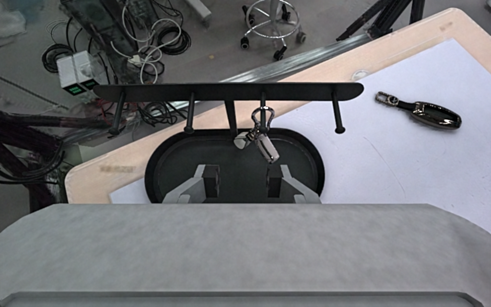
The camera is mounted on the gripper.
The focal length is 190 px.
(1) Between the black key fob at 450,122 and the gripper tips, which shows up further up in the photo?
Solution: In the photo, the black key fob at 450,122 appears further up.
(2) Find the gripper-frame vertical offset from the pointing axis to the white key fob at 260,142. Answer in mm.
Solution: Move 17 millimetres down.
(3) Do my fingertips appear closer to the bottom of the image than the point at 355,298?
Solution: No.
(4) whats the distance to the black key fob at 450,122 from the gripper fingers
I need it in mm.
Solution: Approximately 440 millimetres.
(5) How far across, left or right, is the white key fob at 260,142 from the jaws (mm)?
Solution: It comes to 20 millimetres to the right.
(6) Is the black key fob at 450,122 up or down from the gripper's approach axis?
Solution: Go down.
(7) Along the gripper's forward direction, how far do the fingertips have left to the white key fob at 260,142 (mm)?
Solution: Looks like 79 millimetres.
